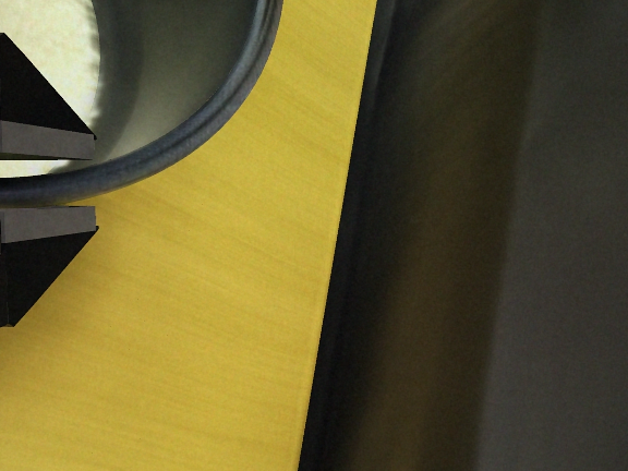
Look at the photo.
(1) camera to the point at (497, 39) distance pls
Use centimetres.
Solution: Looks like 50.3 centimetres.
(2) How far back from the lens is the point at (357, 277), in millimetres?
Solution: 602 millimetres.
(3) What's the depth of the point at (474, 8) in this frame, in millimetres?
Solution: About 584 millimetres.
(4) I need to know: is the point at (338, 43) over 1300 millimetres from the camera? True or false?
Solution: false
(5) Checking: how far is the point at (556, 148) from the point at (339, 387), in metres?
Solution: Roughly 0.264 metres in a straight line.
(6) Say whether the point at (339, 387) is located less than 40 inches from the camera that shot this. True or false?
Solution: true
